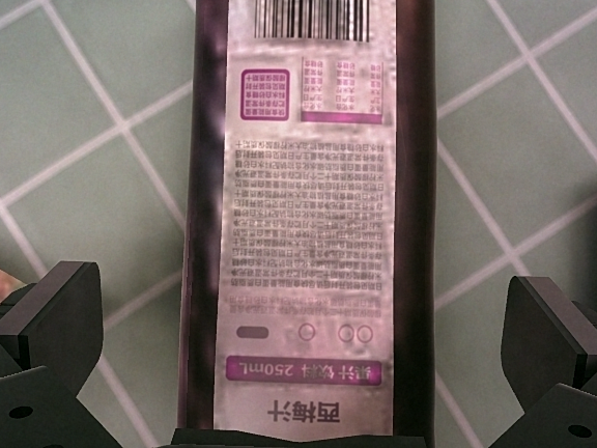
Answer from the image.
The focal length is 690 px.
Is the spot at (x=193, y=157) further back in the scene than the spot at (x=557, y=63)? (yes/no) No
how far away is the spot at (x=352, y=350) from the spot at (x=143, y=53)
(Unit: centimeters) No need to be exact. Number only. 11
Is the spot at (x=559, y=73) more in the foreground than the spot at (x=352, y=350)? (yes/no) No
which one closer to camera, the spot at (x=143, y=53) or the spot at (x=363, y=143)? spot at (x=363, y=143)
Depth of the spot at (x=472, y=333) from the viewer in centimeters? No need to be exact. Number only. 20
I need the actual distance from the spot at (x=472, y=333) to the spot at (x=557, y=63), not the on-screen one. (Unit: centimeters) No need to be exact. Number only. 9
